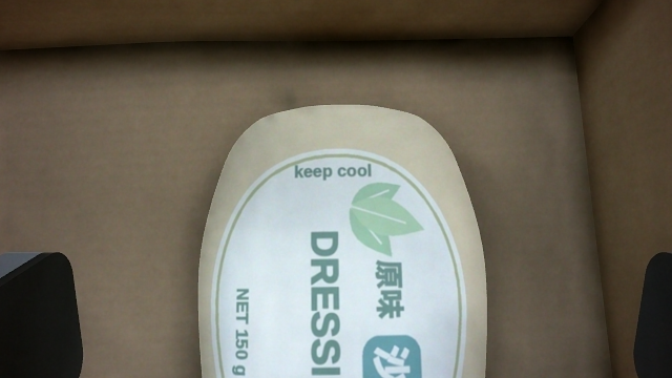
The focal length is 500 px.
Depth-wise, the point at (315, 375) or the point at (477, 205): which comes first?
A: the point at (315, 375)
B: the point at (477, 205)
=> A
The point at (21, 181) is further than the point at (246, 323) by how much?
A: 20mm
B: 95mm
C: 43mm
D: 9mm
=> C
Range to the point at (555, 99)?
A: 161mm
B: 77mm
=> A
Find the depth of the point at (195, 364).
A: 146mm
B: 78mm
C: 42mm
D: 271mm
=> A
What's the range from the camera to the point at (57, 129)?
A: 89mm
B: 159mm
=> B
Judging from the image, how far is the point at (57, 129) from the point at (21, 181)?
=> 19mm.
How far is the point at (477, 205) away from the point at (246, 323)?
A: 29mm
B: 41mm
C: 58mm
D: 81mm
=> D
